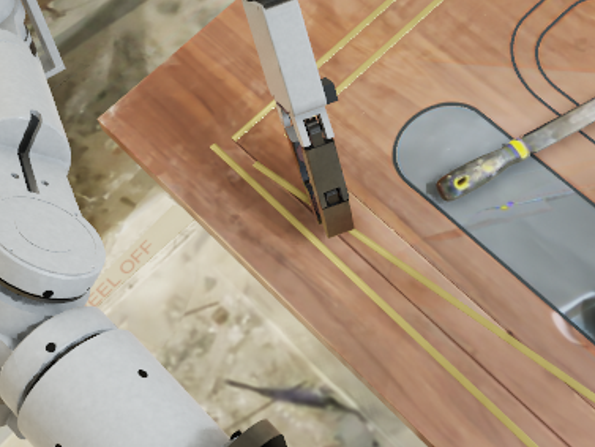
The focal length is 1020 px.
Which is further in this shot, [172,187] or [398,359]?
[172,187]

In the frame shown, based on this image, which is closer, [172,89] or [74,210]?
[74,210]

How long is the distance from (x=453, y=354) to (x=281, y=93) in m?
0.37

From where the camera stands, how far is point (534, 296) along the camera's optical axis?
1.24 m

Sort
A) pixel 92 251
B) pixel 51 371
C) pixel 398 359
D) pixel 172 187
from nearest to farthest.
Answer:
pixel 51 371, pixel 92 251, pixel 398 359, pixel 172 187

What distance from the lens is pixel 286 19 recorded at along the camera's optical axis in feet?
3.65

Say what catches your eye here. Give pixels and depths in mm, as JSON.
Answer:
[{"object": "metal file", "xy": [554, 133], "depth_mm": 1317}, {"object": "long gold strip", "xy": [340, 266], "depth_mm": 1273}]

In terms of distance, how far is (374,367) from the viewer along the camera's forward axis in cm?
121.8

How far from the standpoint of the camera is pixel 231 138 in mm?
1362

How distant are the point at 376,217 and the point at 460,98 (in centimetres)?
19.9

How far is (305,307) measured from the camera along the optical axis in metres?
1.25

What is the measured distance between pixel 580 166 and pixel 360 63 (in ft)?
1.03

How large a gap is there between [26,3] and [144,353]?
18.14 inches

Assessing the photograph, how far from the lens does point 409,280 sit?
126.1cm

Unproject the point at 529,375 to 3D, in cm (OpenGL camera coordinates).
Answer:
(27.0, -17.8, -120.1)

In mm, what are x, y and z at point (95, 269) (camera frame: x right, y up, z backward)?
(-154, -35, -769)

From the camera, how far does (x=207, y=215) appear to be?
131.7cm

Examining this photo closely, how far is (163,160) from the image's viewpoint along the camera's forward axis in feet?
4.45
